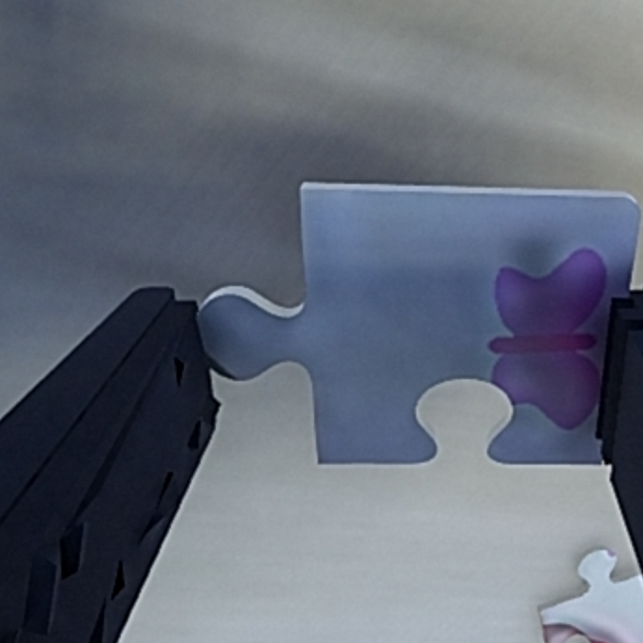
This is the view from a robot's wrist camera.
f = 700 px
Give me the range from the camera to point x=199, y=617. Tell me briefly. Depth: 148 mm.
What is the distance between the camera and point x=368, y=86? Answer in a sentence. It's about 117 mm away.
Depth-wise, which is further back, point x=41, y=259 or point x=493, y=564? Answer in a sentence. Point x=493, y=564 is deeper.
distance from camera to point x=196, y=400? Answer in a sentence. It's about 69 mm away.
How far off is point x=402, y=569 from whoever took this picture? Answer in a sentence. The camera is 148 mm from point x=402, y=569.
